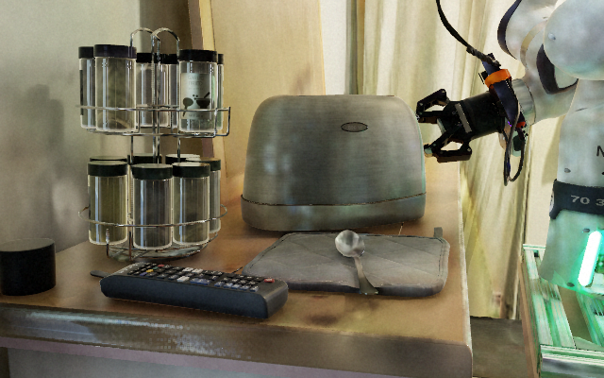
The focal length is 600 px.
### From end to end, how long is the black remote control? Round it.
17 cm.

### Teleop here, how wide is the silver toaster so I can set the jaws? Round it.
18 cm.

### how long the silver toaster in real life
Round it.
26 cm.

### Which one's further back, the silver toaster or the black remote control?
The silver toaster.

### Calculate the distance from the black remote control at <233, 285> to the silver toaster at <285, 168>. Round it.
30 cm.

